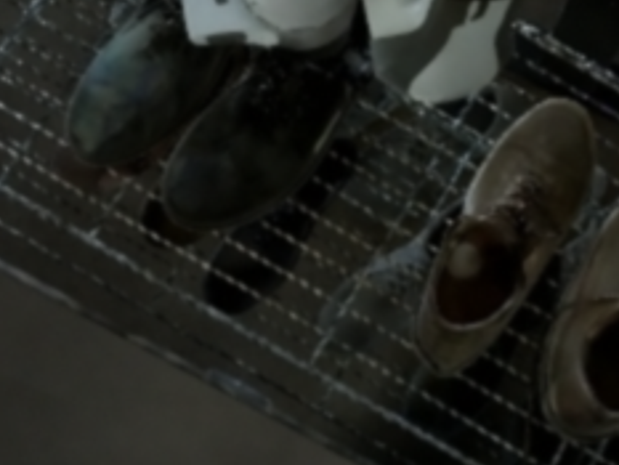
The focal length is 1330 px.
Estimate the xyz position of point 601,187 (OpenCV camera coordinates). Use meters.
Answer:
(0.398, -0.061, 1.796)

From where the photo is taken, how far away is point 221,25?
1.022 metres

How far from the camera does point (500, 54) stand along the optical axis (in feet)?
2.977

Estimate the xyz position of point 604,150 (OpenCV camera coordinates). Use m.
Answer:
(0.421, -0.118, 1.883)

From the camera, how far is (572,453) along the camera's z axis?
5.226 ft

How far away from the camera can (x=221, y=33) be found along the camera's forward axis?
1024mm

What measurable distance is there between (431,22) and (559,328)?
44.3 cm

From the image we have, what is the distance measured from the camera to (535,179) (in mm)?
1214

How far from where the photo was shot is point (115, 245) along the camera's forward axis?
1.872 meters

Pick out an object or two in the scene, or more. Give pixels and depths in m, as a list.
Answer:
- black shoe (261, 171): 1.220 m

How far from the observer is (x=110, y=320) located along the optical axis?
5.924 feet

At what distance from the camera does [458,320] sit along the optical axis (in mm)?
1220
